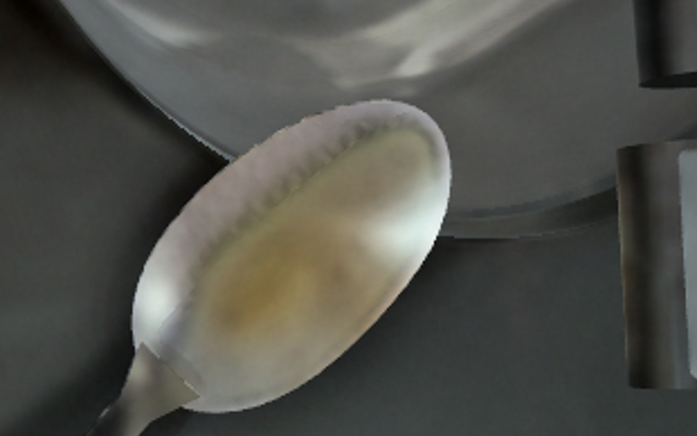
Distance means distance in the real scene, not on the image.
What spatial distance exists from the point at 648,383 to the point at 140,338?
3.43 inches

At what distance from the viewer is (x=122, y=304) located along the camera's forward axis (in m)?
0.21

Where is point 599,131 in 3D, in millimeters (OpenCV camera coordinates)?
(53, -18, 279)

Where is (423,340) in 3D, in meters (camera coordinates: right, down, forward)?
(0.013, 0.022, 0.231)

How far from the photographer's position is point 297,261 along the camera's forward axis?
0.22m

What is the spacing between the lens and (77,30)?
0.667 feet

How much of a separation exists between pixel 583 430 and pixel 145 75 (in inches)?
4.15

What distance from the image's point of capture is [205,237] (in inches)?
8.30

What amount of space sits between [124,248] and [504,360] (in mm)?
72

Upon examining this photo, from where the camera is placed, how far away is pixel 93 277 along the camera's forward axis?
21.2 cm

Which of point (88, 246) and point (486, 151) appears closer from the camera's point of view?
point (88, 246)

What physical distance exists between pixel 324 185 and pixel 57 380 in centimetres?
5.4

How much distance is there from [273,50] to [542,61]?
0.07 meters

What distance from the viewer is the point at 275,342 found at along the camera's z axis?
0.22 metres

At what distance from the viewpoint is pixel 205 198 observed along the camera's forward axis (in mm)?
206

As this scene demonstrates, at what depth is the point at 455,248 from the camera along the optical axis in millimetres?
229

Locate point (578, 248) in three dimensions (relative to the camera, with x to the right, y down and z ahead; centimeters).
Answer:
(4.1, 0.5, 23.6)

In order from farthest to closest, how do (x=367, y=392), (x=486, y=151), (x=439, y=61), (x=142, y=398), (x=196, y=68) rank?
(x=439, y=61), (x=196, y=68), (x=486, y=151), (x=367, y=392), (x=142, y=398)

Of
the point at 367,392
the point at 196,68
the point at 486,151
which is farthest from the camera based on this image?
the point at 196,68

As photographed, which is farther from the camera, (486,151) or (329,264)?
(486,151)

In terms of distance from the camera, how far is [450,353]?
233 mm

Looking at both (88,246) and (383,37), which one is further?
(383,37)
